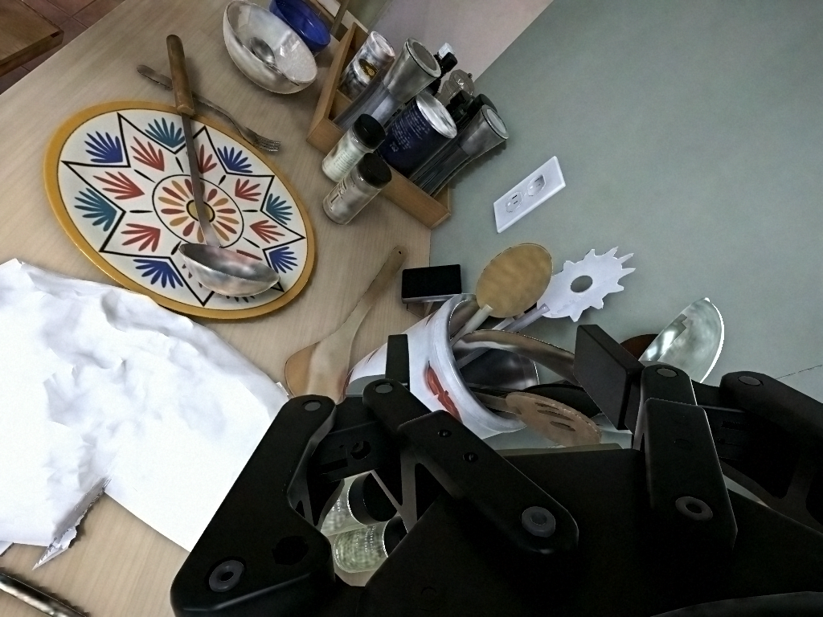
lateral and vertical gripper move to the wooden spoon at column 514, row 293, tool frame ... 0.073 meters to the right and 0.051 meters down
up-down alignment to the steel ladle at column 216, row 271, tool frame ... 0.030 meters down
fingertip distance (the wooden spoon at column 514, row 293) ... 0.237 meters
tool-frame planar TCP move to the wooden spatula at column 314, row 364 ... 0.126 meters to the left and 0.156 meters down
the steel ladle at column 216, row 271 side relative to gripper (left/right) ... left
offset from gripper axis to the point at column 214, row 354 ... 0.202 meters to the left and 0.105 meters down
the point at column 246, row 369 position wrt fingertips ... 0.178 meters to the left, 0.126 meters down and 0.228 meters forward
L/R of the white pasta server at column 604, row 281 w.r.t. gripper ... right
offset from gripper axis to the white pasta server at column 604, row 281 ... 0.161 meters to the right and 0.045 meters down
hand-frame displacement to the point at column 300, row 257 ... 0.149 meters to the left, 0.053 meters down and 0.379 meters forward
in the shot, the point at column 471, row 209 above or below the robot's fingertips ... above
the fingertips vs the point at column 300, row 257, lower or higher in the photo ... lower
